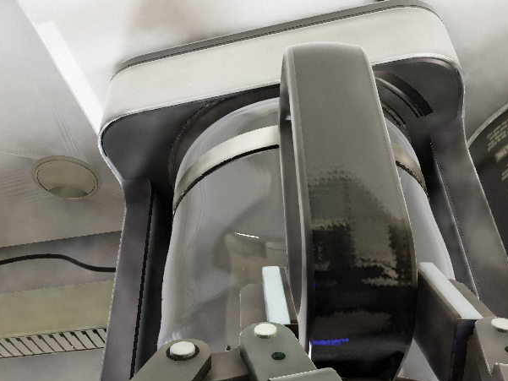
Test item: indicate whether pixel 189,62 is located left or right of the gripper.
Left
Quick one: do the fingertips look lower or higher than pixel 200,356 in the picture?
Higher
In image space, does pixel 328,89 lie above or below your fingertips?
Above
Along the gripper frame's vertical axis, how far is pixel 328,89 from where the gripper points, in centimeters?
Up by 5.9 cm
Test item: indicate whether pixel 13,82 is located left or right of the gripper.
Left
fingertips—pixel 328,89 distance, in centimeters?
6.9 cm
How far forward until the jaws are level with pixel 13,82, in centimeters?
35.2 cm
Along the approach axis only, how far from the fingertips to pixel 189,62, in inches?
5.9 in
